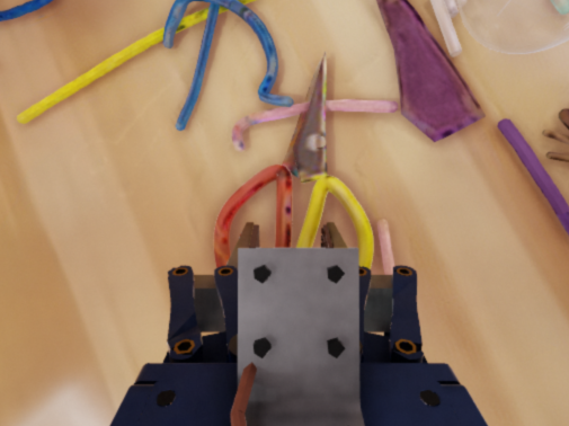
<question>Does the long yellow rod seen at x=81, y=81 or the point at x=210, y=321 sit farther from the camera?</question>
<answer>the long yellow rod seen at x=81, y=81</answer>
<question>Does the long purple cord seen at x=530, y=157 or the point at x=169, y=399 sit farther from the camera?</question>
<answer>the long purple cord seen at x=530, y=157</answer>
<question>Does the large scissors seen at x=309, y=156 or the point at x=303, y=344 sit farther from the camera?</question>
<answer>the large scissors seen at x=309, y=156</answer>
<question>Does the point at x=239, y=276 or the clear ball seen at x=468, y=15 sit farther from the camera?</question>
<answer>the clear ball seen at x=468, y=15</answer>
<question>Does the point at x=361, y=318 or the point at x=256, y=393 sit farther from the camera?</question>
<answer>the point at x=361, y=318</answer>
<question>What's the depth to the point at x=178, y=125, in millimeters?</question>
<answer>219 millimeters</answer>
<question>What's the length of the vector from the long yellow rod seen at x=81, y=81 to the point at x=169, y=399, in millimeters?</question>
<answer>225 millimeters</answer>
<question>What's the spatial distance between the point at x=178, y=125 and the long purple cord seen at x=530, y=157, in millimeters?</question>
<answer>221 millimeters</answer>
